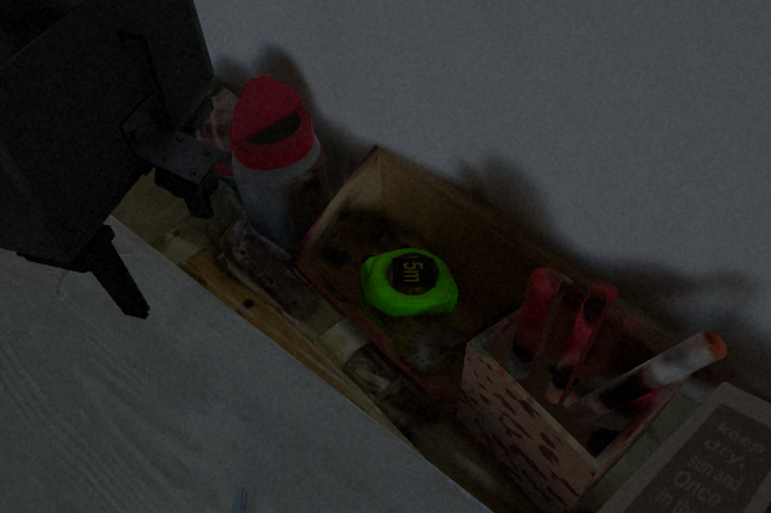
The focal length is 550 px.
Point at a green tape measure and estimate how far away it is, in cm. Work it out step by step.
Position in the image: (420, 276)
Endpoints: (361, 301), (452, 278)
Size in the image = √((452 - 361)² + (301 - 278)²) = 94 px
True size ≈ 6.9 cm
Distance from the camera = focal length × true size / size in the image = 550 × 6.9 / 94 = 40.4 cm
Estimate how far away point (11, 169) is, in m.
0.211
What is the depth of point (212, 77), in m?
0.330
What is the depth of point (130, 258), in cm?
41.8
